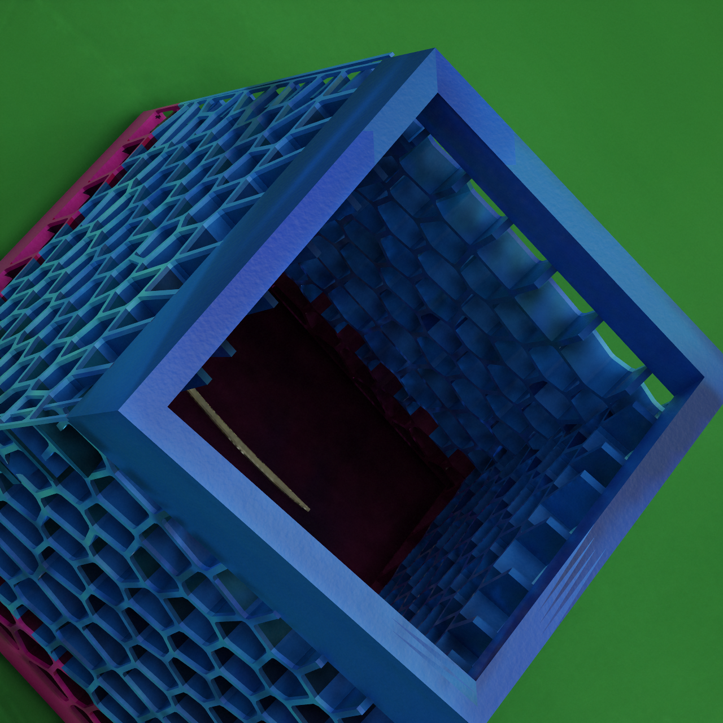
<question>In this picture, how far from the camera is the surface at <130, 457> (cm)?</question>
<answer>That's 40.4 centimetres.</answer>
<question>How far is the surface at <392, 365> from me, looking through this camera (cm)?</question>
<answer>Depth: 56.4 centimetres.</answer>
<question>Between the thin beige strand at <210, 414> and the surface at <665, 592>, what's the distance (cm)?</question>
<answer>Roughly 14.3 centimetres.</answer>
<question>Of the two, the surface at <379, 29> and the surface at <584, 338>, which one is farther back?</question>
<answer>The surface at <379, 29> sits farther back.</answer>
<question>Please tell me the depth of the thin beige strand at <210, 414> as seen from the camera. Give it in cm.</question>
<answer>57.8 centimetres.</answer>
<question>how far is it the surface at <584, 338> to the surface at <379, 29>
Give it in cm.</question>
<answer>About 20.4 centimetres apart.</answer>
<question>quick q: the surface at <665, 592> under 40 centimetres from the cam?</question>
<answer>No</answer>
